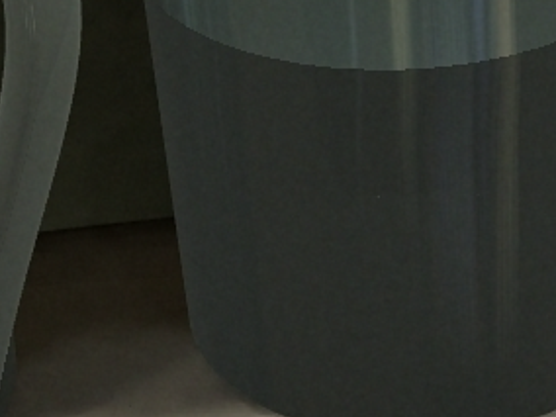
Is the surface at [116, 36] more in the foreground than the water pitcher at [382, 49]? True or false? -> false
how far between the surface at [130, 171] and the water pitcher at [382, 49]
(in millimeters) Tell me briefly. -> 194mm
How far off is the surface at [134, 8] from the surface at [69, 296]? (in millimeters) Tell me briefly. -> Just about 92mm.
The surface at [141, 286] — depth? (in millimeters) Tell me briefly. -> That's 1018mm.
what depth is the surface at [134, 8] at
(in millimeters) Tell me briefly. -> The depth is 1012mm.
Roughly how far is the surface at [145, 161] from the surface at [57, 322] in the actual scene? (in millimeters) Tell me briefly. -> It comes to 65mm.
